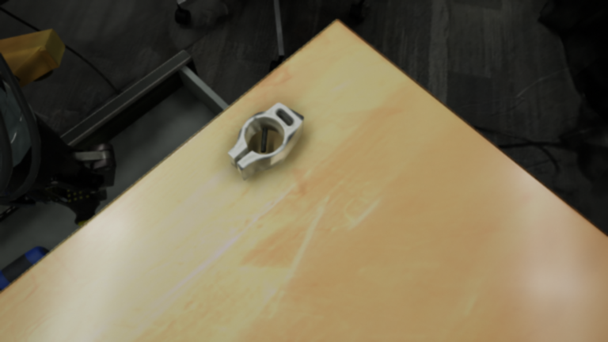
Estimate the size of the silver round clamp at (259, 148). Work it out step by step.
Actual size ≈ 5.5 cm
Opposite edges: (240, 176), (288, 107)
Size in the image = √((288 − 240)² + (176 − 107)²) = 84 px
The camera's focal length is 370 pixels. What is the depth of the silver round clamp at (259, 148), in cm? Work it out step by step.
Depth = focal length × actual size / size in the image = 370 × 5.5 / 84 = 24.2 cm
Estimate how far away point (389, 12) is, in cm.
144.6
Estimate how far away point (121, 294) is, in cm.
21.6
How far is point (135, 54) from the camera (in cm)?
129.7
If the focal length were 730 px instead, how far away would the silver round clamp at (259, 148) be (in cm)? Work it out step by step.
Depth = focal length × actual size / size in the image = 730 × 5.5 / 84 = 47.8 cm
